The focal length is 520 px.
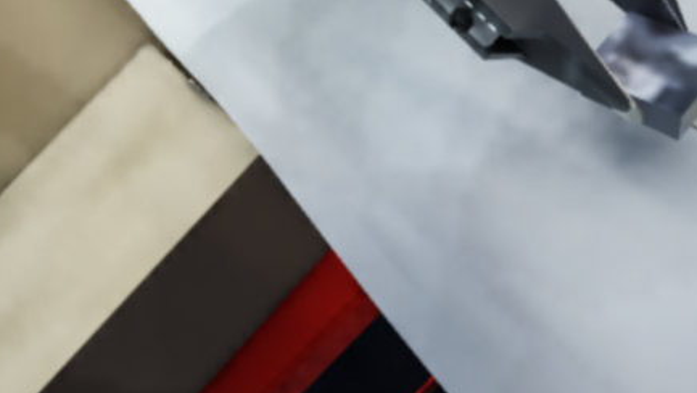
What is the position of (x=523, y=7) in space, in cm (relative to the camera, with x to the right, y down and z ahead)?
(3.5, -3.7, 10.3)

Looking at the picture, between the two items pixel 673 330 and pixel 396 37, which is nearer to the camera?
pixel 673 330

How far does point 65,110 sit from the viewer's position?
0.67m

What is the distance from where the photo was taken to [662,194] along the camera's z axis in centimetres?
12.8

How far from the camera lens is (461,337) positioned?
0.14 m

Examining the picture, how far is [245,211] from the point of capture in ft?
1.63

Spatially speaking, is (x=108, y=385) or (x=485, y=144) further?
(x=108, y=385)

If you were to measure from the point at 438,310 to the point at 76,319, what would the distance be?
438mm

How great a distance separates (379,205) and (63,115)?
601 mm

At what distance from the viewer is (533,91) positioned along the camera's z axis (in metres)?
0.16

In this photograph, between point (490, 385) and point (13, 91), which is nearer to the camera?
point (490, 385)

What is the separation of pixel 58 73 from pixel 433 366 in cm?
63.0

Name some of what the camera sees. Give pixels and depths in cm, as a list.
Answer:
- small electronic component (638,52): 11.2 cm
- stool (321,334): 55.2 cm
- carton (70,318): 49.4 cm

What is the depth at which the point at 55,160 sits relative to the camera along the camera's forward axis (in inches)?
24.54

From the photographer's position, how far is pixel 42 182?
615 mm

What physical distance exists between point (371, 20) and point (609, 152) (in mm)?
113

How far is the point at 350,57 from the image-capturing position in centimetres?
21.1

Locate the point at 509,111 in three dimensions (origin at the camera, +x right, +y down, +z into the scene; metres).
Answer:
(0.052, -0.027, 0.164)
